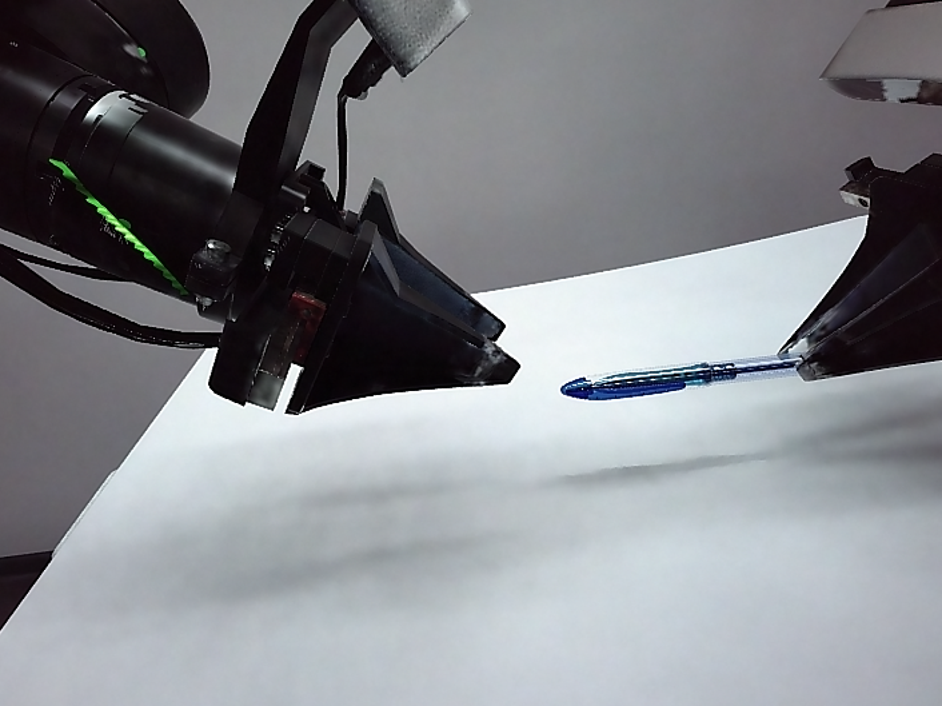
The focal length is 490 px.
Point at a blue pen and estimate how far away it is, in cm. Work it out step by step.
Position in the image: (723, 375)
Edges: (712, 373), (800, 363)
Size in the image = √((800 - 712)² + (373 - 363)²) = 89 px
Actual size ≈ 3.8 cm
Distance from the camera = focal length · actual size / size in the image = 490 · 3.8 / 89 = 20.9 cm
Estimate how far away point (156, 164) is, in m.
0.144
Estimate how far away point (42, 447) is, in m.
1.014
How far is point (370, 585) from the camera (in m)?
0.227
